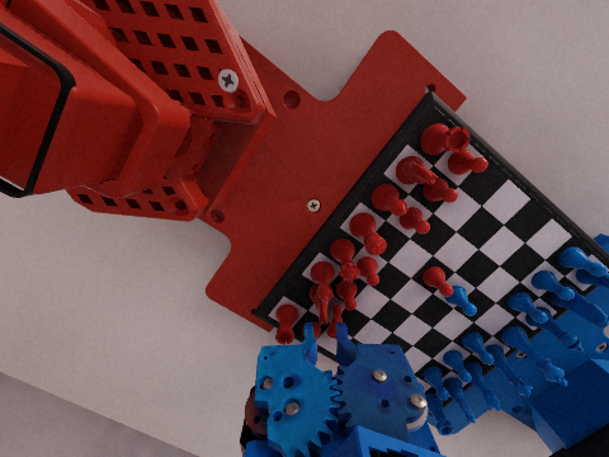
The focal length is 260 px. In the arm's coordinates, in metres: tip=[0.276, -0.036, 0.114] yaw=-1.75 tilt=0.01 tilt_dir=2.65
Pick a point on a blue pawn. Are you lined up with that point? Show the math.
Blue pawn: at (461, 292)
Spot straight below the gripper: (309, 295)
Gap right in the picture ≈ 0.105 m
Gap up in the picture ≈ 0.006 m
Picture right, in the arm's axes = (cos(yaw), sin(yaw)) = (cos(-1.75), sin(-1.75)) = (-0.178, -0.984)
Picture up, in the arm's axes = (-sin(yaw), cos(yaw)) = (0.984, -0.178)
Move = gap right × picture right + gap up × picture up = 0.105 × (-0.178, -0.984) + 0.006 × (0.984, -0.178) = (-0.013, -0.104) m
Target = tip + move = (0.276, -0.036) + (-0.013, -0.104) = (0.263, -0.140) m
Length of the move = √((-0.013)² + (-0.104)²) = 0.105 m
Lined up (within 0.02 m)? 0.105 ≥ 0.02, so no
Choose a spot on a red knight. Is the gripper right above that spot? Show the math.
Red knight: at (409, 168)
Spot straight below the gripper: (309, 295)
Gap right in the picture ≈ 0.055 m
Gap up in the picture ≈ 0.091 m
Picture right, in the arm's axes = (cos(yaw), sin(yaw)) = (cos(-1.75), sin(-1.75)) = (-0.178, -0.984)
Picture up, in the arm's axes = (-sin(yaw), cos(yaw)) = (0.984, -0.178)
Move = gap right × picture right + gap up × picture up = 0.055 × (-0.178, -0.984) + 0.091 × (0.984, -0.178) = (0.080, -0.070) m
Target = tip + move = (0.276, -0.036) + (0.080, -0.070) = (0.356, -0.106) m
Length of the move = √(0.080² + (-0.070)²) = 0.106 m
Lined up (within 0.02 m)? 0.106 ≥ 0.02, so no
